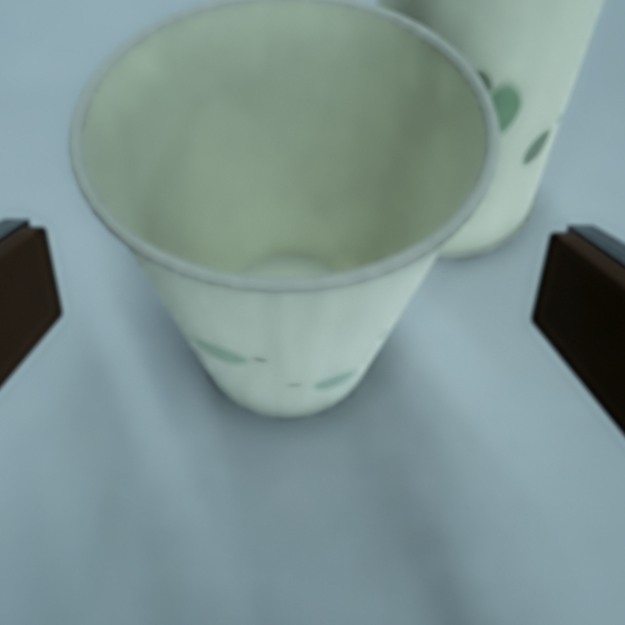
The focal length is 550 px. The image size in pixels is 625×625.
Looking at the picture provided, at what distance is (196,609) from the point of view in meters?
0.129

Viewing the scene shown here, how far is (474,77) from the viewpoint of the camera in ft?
0.332

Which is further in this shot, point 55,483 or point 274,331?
point 55,483

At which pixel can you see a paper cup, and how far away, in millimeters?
[303,168], 148 millimeters

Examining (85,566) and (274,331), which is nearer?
(274,331)

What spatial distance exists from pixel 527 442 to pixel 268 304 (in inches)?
4.01

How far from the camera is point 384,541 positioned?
0.455ft

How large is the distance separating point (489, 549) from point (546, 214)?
115mm

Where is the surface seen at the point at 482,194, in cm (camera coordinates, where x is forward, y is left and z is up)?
(8.7, -2.6, 1.8)

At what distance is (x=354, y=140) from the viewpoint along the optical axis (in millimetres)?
136

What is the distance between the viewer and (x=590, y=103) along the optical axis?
0.743 ft

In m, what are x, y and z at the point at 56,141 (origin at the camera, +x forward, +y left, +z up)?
(0.207, 0.098, 0.066)

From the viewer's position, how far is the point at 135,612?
12.8cm

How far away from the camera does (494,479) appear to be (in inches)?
5.82

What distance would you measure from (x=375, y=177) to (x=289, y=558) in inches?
3.83

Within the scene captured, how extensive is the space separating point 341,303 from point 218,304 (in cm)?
2.0

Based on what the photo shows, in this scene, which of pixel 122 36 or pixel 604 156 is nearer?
pixel 604 156

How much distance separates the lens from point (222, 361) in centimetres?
11.9
